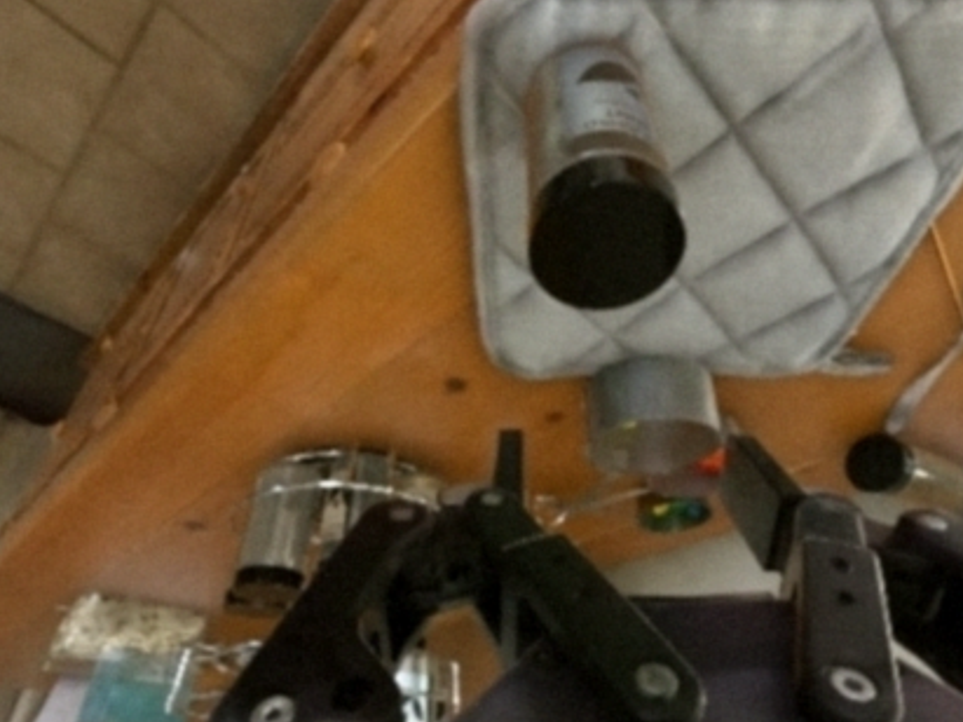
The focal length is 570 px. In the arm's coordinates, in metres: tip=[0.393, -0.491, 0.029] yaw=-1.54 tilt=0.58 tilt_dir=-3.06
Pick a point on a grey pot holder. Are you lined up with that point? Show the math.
Grey pot holder: at (854, 137)
Where the gripper would land: (588, 202)
Offset right in the picture ≈ 0.101 m
Offset up in the picture ≈ 0.030 m
Picture right, in the arm's axes = (cos(yaw), sin(yaw)) = (cos(-1.54), sin(-1.54)) = (0.031, -1.000)
Picture up, in the arm's axes = (-sin(yaw), cos(yaw)) = (1.000, 0.031)
Move = offset right * picture right + offset up * picture up = 0.101 * (0.031, -1.000) + 0.030 * (1.000, 0.031) = (0.033, -0.100) m
Goal = tip + move = (0.393, -0.491) + (0.033, -0.100) = (0.426, -0.591) m
Length of the move = sqrt(0.033^2 + (-0.100)^2) = 0.105 m
Lined up (within 0.02 m)? 0.105 >= 0.02, so no
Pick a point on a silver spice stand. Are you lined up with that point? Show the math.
Silver spice stand: at (315, 460)
Where the gripper would land: (588, 202)
Offset right in the picture ≈ -0.184 m
Offset up in the picture ≈ -0.224 m
Picture right, in the arm's axes = (cos(yaw), sin(yaw)) = (cos(-1.54), sin(-1.54)) = (0.031, -1.000)
Picture up, in the arm's axes = (-sin(yaw), cos(yaw)) = (1.000, 0.031)
Move = offset right * picture right + offset up * picture up = -0.184 * (0.031, -1.000) + (-0.224) * (1.000, 0.031) = (-0.230, 0.177) m
Goal = tip + move = (0.393, -0.491) + (-0.230, 0.177) = (0.163, -0.314) m
Length of the move = sqrt((-0.230)^2 + 0.177^2) = 0.290 m
Lined up (within 0.02 m)? 0.290 >= 0.02, so no
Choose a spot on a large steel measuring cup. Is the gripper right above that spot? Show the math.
Large steel measuring cup: at (685, 425)
Where the gripper would land: (588, 202)
Offset right in the picture ≈ 0.083 m
Offset up in the picture ≈ -0.167 m
Picture right, in the arm's axes = (cos(yaw), sin(yaw)) = (cos(-1.54), sin(-1.54)) = (0.031, -1.000)
Picture up, in the arm's axes = (-sin(yaw), cos(yaw)) = (1.000, 0.031)
Move = offset right * picture right + offset up * picture up = 0.083 * (0.031, -1.000) + (-0.167) * (1.000, 0.031) = (-0.164, -0.088) m
Goal = tip + move = (0.393, -0.491) + (-0.164, -0.088) = (0.229, -0.579) m
Length of the move = sqrt((-0.164)^2 + (-0.088)^2) = 0.186 m
Lined up (within 0.02 m)? 0.186 >= 0.02, so no
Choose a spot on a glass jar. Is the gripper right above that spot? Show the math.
Glass jar: at (582, 116)
Where the gripper would land: (588, 202)
Offset right in the picture ≈ -0.013 m
Offset up in the picture ≈ 0.063 m
Picture right, in the arm's axes = (cos(yaw), sin(yaw)) = (cos(-1.54), sin(-1.54)) = (0.031, -1.000)
Picture up, in the arm's axes = (-sin(yaw), cos(yaw)) = (1.000, 0.031)
Move = offset right * picture right + offset up * picture up = -0.013 * (0.031, -1.000) + 0.063 * (1.000, 0.031) = (0.063, 0.015) m
Goal = tip + move = (0.393, -0.491) + (0.063, 0.015) = (0.456, -0.476) m
Length of the move = sqrt(0.063^2 + 0.015^2) = 0.065 m
Lined up (within 0.02 m)? 0.065 >= 0.02, so no
